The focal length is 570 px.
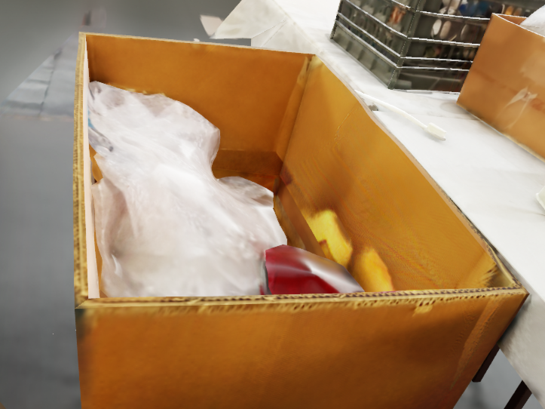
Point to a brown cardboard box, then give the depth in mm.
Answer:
[287, 367], 524 mm

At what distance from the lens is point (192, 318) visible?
0.452m

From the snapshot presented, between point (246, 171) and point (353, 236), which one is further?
point (246, 171)

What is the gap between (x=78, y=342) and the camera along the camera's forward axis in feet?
1.422

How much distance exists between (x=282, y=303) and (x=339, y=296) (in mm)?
56

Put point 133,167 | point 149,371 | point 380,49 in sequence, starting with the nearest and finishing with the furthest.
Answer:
1. point 149,371
2. point 133,167
3. point 380,49

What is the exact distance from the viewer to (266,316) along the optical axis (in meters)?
0.474

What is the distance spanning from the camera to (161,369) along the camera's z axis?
477 millimetres

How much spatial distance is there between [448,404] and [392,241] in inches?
8.34

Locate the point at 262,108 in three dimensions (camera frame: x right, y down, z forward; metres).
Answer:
(-0.019, -0.180, 1.064)

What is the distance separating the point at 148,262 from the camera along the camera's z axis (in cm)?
68.1

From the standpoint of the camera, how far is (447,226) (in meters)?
0.665

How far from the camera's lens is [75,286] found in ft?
1.416

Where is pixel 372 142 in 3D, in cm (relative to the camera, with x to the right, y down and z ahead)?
(14.4, -9.1, 83.9)

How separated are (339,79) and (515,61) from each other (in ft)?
0.876

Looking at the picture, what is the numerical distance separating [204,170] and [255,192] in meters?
0.174

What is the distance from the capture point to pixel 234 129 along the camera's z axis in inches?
42.03
